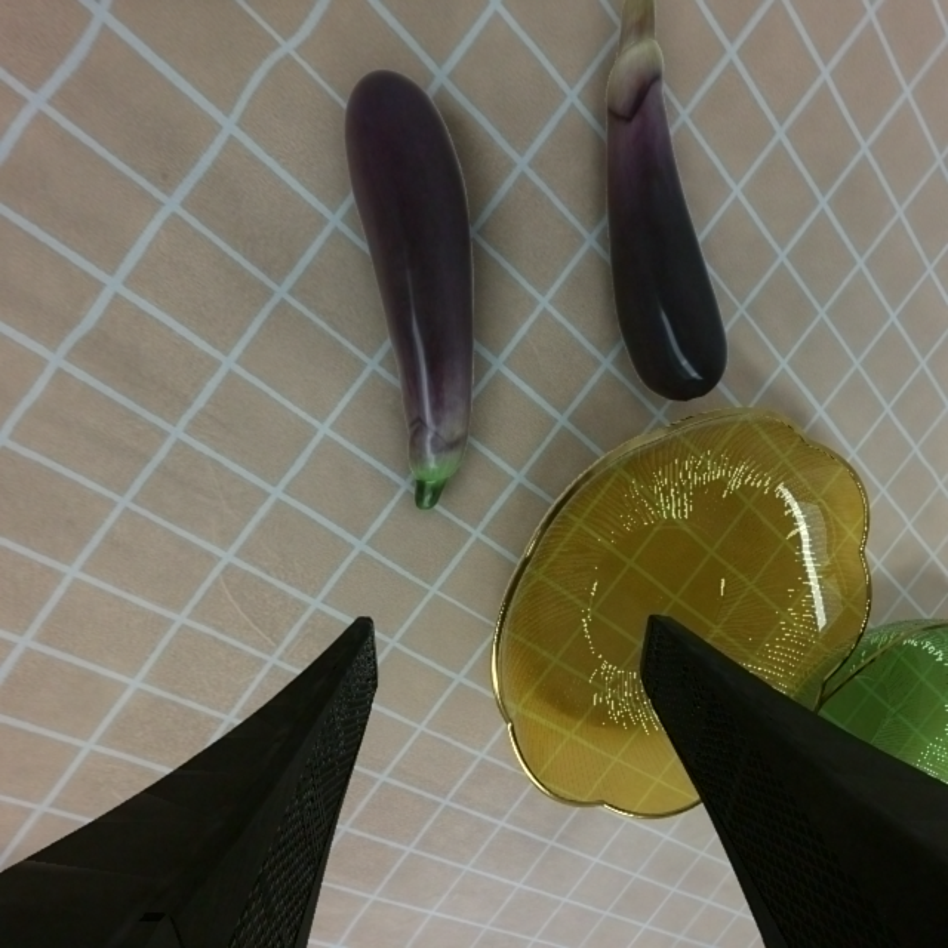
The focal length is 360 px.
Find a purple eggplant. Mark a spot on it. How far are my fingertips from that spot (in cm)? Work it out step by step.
Where the fingertips would meet: at (511, 643), depth ≈ 10.5 cm
Purple eggplant: at (406, 157), depth ≈ 12.3 cm
Forward = object depth − fingertip depth = 12.3 − 10.5 = 1.8 cm
Right of the fingertips ≈ -3.4 cm
Down from the fingertips ≈ -15.7 cm
Distance = √(forward² + right² + down²) = √(1.8² + (-3.4)² + (-15.7)²) = 16.2 cm
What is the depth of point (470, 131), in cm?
16.5
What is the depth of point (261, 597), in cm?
18.3
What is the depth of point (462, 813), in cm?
23.8
